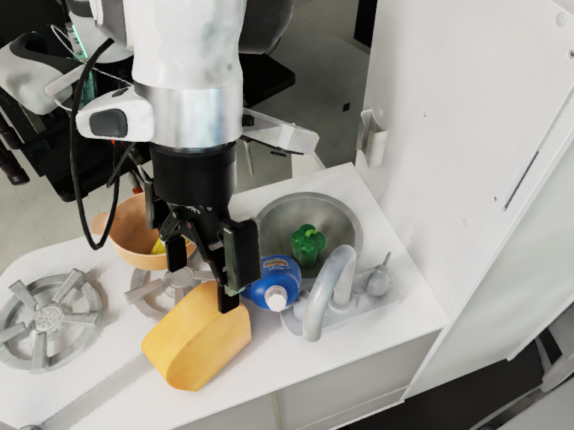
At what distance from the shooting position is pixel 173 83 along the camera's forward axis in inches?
12.80

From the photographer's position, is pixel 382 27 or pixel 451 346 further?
pixel 451 346

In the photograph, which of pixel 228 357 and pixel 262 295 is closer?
pixel 262 295

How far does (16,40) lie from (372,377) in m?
0.94

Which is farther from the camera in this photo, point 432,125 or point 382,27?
point 382,27

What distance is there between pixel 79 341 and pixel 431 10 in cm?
53.9

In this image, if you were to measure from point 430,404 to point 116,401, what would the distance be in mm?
641

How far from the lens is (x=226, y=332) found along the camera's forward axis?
48.9cm

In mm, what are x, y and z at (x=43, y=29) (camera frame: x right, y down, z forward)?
(-700, -534, 1290)

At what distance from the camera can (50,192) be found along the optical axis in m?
1.92

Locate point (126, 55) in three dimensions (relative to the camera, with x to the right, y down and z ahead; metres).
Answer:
(-0.379, -0.377, 1.060)

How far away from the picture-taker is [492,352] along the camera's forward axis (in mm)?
823

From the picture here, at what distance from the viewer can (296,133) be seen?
1.300 feet

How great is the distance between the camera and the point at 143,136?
35.0 centimetres

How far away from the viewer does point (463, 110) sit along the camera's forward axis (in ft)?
1.38

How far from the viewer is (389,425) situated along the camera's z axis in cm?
88.4

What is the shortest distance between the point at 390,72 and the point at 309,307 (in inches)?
11.64
